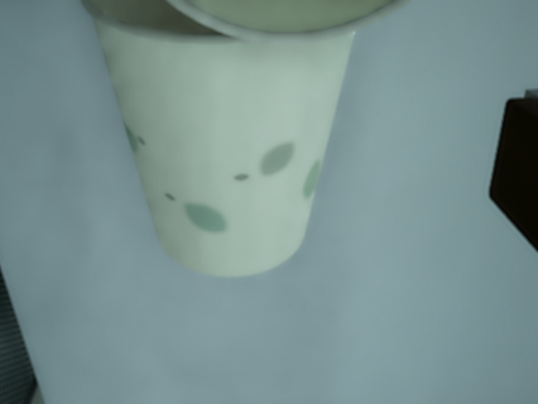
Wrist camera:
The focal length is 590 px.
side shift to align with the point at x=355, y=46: right 4.4 centimeters
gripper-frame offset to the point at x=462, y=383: right 11.8 centimeters / down 18.0 centimeters / forward 14.3 centimeters
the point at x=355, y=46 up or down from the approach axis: down
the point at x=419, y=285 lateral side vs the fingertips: right
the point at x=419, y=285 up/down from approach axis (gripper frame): down 11.8 centimeters
